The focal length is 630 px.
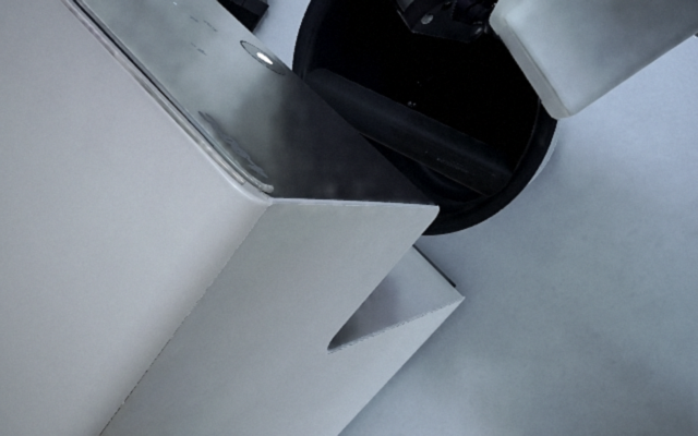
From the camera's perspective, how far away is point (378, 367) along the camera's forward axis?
425mm

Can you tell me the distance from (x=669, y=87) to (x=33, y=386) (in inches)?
17.02

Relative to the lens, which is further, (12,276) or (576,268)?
(576,268)

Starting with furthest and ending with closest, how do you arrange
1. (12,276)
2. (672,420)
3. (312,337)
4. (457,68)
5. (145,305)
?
(457,68) → (672,420) → (312,337) → (12,276) → (145,305)

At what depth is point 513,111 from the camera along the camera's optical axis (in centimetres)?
48.4

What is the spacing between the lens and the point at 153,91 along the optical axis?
14.2cm

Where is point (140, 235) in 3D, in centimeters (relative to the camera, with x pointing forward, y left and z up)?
(14.6, 4.8, -0.4)

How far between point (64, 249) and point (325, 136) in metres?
0.091

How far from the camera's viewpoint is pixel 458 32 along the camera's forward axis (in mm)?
292

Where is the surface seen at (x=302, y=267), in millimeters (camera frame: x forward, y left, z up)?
(181, 13, -14)

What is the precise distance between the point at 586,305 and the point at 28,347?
0.397 metres

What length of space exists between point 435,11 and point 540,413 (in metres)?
0.336

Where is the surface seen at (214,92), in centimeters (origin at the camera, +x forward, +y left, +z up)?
(17.3, 3.7, 3.4)

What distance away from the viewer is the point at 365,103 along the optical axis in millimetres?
388

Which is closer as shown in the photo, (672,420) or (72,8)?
(72,8)

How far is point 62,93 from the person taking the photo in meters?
0.157

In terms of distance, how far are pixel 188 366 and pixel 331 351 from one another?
12.2 centimetres

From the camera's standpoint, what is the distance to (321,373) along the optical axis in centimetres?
30.5

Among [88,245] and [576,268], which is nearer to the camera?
[88,245]

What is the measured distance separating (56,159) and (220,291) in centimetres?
5.4

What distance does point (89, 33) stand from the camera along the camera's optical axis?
15.3 cm

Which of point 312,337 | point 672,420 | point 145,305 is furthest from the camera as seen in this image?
point 672,420

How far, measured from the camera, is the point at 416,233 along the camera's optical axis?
0.243 m
